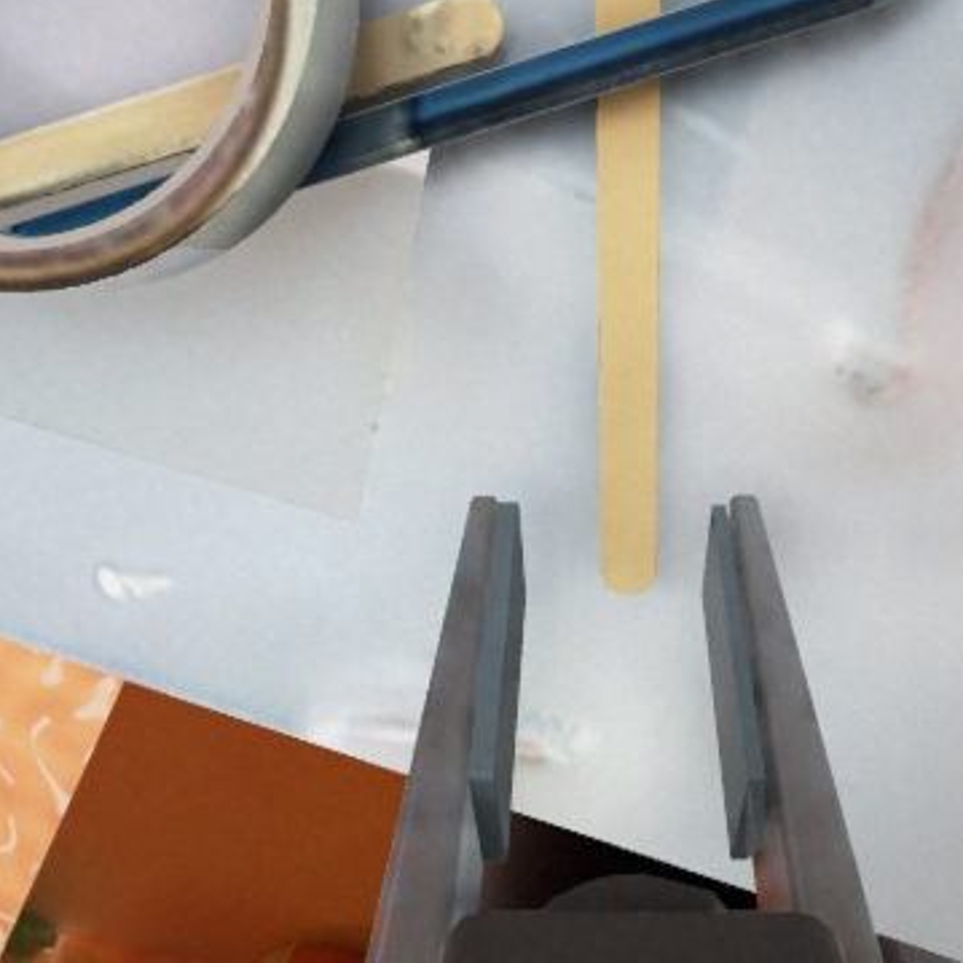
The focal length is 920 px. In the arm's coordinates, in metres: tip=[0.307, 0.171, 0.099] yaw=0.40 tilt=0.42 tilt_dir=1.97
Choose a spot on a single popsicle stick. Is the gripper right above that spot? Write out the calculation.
Single popsicle stick: pixel (623, 529)
Going straight down, the gripper lands at: (611, 503)
Gap right in the picture: about 0.002 m
Gap up in the picture: about -0.005 m
Picture right, in the arm's axes = (cos(yaw), sin(yaw)) = (cos(0.40), sin(0.40)) = (0.921, 0.389)
Picture up, in the arm's axes = (-sin(yaw), cos(yaw)) = (-0.389, 0.921)
Move = gap right * picture right + gap up * picture up = 0.002 * (0.921, 0.389) + (-0.005) * (-0.389, 0.921) = (0.004, -0.004) m
Target = tip + move = (0.307, 0.171) + (0.004, -0.004) = (0.311, 0.167) m
Distance to move = sqrt(0.004^2 + (-0.004)^2) = 0.006 m
Lined up (within 0.02 m)? 0.006 < 0.02, so yes
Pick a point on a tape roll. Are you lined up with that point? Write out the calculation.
Tape roll: pixel (272, 132)
Going straight down, the gripper lands at: (611, 503)
Gap right in the picture: about -0.044 m
Gap up in the picture: about 0.060 m
Picture right, in the arm's axes = (cos(yaw), sin(yaw)) = (cos(0.40), sin(0.40)) = (0.921, 0.389)
Picture up, in the arm's axes = (-sin(yaw), cos(yaw)) = (-0.389, 0.921)
Move = gap right * picture right + gap up * picture up = -0.044 * (0.921, 0.389) + 0.060 * (-0.389, 0.921) = (-0.064, 0.038) m
Target = tip + move = (0.307, 0.171) + (-0.064, 0.038) = (0.243, 0.209) m
Distance to move = sqrt((-0.064)^2 + 0.038^2) = 0.074 m
Lined up (within 0.02 m)? 0.074 >= 0.02, so no
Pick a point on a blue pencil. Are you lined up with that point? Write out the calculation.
Blue pencil: pixel (650, 49)
Going straight down, the gripper lands at: (611, 503)
Gap right in the picture: about 0.004 m
Gap up in the picture: about 0.072 m
Picture right, in the arm's axes = (cos(yaw), sin(yaw)) = (cos(0.40), sin(0.40)) = (0.921, 0.389)
Picture up, in the arm's axes = (-sin(yaw), cos(yaw)) = (-0.389, 0.921)
Move = gap right * picture right + gap up * picture up = 0.004 * (0.921, 0.389) + 0.072 * (-0.389, 0.921) = (-0.024, 0.068) m
Target = tip + move = (0.307, 0.171) + (-0.024, 0.068) = (0.283, 0.239) m
Distance to move = sqrt((-0.024)^2 + 0.068^2) = 0.072 m
Lined up (within 0.02 m)? 0.072 >= 0.02, so no
